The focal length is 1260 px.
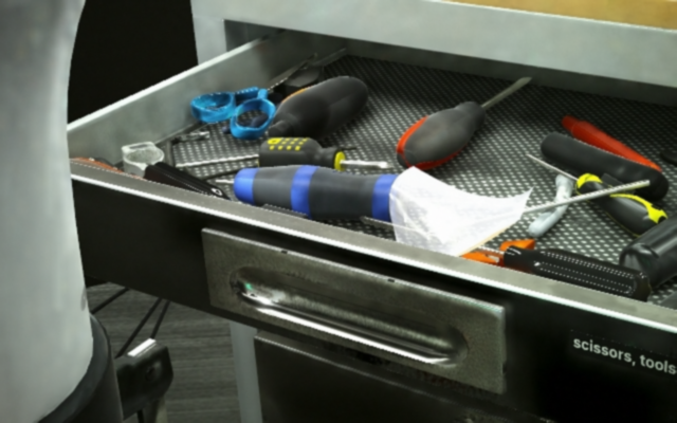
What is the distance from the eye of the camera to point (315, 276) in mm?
692

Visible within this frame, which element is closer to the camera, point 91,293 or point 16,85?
point 16,85

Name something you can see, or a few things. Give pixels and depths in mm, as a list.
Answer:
- open drawer (367, 281): 670 mm
- long steel rod (526, 212): 796 mm
- blue handled scissors (257, 105): 999 mm
- clear plastic bag (439, 217): 769 mm

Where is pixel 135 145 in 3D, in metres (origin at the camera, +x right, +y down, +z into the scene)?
(-0.151, -0.049, 0.938)

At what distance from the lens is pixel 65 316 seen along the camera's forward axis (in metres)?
0.349

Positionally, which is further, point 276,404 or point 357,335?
point 276,404

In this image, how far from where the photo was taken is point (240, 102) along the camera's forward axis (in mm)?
1022

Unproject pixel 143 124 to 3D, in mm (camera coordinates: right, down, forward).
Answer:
(-149, -67, 962)

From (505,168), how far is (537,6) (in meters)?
0.115

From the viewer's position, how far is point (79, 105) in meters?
2.247

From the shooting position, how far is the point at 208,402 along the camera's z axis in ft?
6.595

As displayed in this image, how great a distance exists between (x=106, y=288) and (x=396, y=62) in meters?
1.390

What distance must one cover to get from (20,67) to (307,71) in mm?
765

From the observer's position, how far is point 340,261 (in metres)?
0.682

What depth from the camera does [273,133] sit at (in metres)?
0.922

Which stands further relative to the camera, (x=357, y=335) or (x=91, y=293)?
(x=91, y=293)

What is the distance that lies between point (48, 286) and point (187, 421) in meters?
1.664

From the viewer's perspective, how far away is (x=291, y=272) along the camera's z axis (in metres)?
0.702
